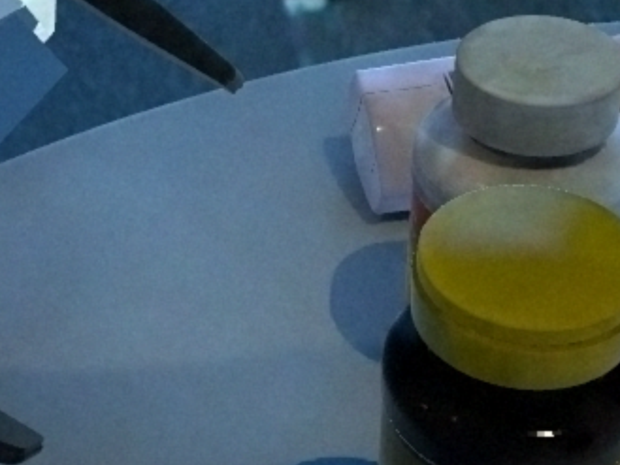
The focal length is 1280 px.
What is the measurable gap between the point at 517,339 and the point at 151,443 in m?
0.146

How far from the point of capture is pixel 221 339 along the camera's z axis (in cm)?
36.3

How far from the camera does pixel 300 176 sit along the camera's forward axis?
0.422 metres

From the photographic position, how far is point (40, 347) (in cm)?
36.0

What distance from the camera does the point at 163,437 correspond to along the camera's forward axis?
0.334 meters

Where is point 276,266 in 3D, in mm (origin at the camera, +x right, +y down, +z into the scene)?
(-10, 10, 387)

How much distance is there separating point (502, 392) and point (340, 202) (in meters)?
0.190

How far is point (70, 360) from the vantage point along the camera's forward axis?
0.356 meters

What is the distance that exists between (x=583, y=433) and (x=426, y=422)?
1.06 inches

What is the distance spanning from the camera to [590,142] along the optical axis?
0.971 feet

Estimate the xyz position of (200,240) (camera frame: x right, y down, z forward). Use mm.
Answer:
(-34, 2, 397)

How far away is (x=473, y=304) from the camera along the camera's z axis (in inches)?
8.50

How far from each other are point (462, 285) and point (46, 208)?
22.1 centimetres

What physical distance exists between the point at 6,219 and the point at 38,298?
1.62 inches

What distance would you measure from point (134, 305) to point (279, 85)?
0.407 ft

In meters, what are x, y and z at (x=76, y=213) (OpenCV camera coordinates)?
(-0.075, -0.006, 0.407)

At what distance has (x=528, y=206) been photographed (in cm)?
23.5

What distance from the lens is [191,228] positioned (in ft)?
1.317
